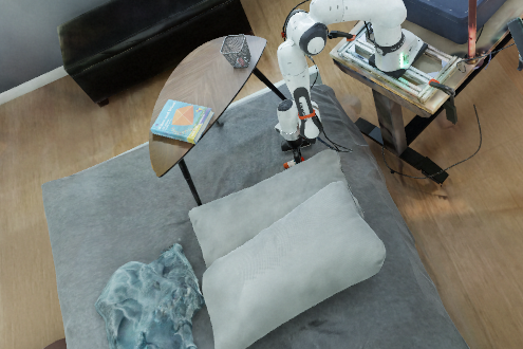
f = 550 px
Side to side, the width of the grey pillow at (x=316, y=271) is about thirty-six centimetres.
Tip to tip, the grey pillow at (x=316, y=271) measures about seventy-five centimetres.
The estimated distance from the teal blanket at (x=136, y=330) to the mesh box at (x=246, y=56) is one hundred twenty-eight centimetres.
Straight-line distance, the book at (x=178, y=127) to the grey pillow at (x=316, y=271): eighty-two centimetres.
